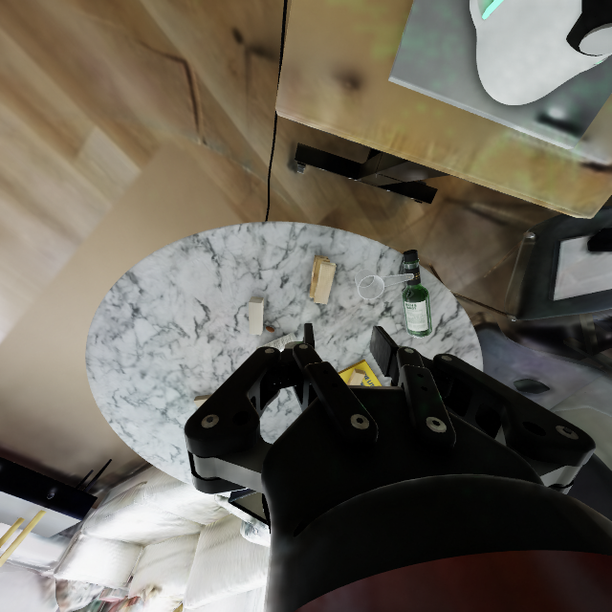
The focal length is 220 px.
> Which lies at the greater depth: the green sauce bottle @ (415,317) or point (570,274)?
Point (570,274), by depth.
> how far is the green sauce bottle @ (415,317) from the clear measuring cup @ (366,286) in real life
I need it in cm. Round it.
Estimated: 11 centimeters.
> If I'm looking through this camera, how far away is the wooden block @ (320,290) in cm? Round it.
39 centimeters.
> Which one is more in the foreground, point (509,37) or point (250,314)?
I'd say point (509,37).
